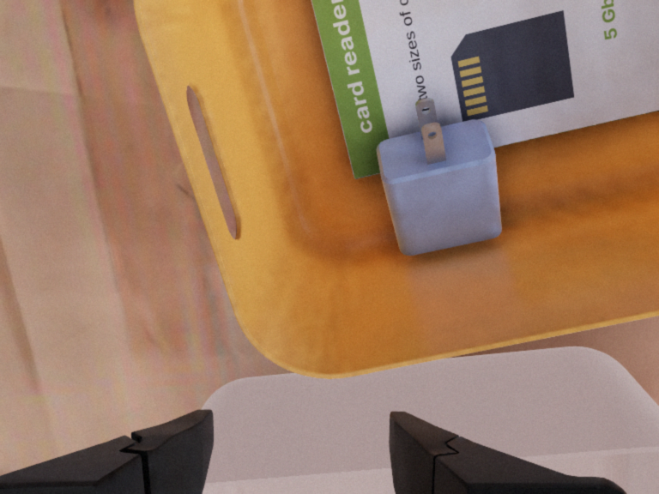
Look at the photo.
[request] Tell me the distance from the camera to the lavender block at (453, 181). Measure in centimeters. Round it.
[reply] 24 centimetres
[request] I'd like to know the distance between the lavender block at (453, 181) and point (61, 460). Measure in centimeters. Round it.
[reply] 15 centimetres
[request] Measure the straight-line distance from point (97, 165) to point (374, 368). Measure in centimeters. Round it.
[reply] 14 centimetres
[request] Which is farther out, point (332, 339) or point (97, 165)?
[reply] Point (97, 165)
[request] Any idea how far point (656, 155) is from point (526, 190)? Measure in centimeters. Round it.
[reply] 5 centimetres
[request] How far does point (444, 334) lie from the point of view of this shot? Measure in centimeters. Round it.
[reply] 22 centimetres
